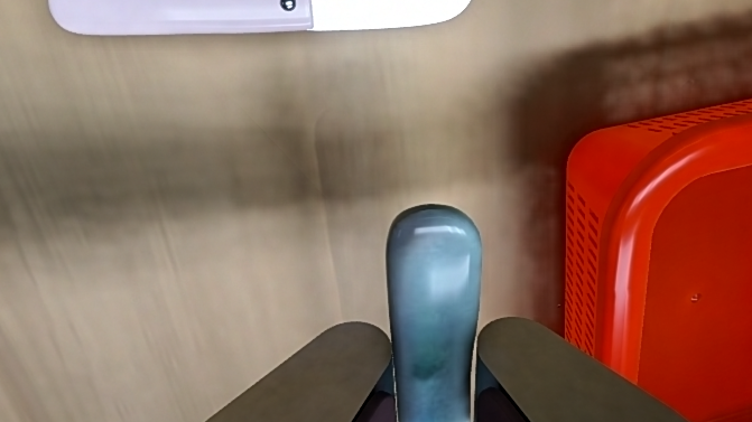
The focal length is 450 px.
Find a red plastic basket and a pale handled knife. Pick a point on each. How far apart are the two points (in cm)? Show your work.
Red plastic basket: pixel (683, 214), depth ≈ 27.9 cm
Pale handled knife: pixel (382, 5), depth ≈ 20.0 cm
Difference across the image ≈ 20.8 cm
Depth difference = 27.9 − 20.0 = 7.9 cm
Straight-line distance = √(difference across the image² + depth difference²) = √(20.8² + 7.9²) = 22.2 cm
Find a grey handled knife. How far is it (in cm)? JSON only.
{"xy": [428, 278], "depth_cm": 10.0}
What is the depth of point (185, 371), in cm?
26.3
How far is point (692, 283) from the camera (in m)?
0.30
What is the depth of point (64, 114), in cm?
19.8
